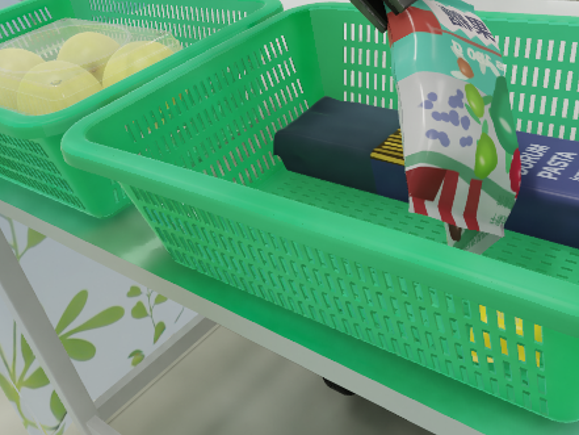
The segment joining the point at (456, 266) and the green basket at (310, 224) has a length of 0.066 meters.
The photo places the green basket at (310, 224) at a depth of 0.266 meters.
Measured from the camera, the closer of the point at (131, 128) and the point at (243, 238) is the point at (243, 238).
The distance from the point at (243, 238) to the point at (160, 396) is 1.086 meters.
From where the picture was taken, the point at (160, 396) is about 1.335 meters away.
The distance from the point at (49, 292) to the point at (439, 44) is 0.902 meters.
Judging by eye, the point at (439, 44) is 0.319 meters from the camera.
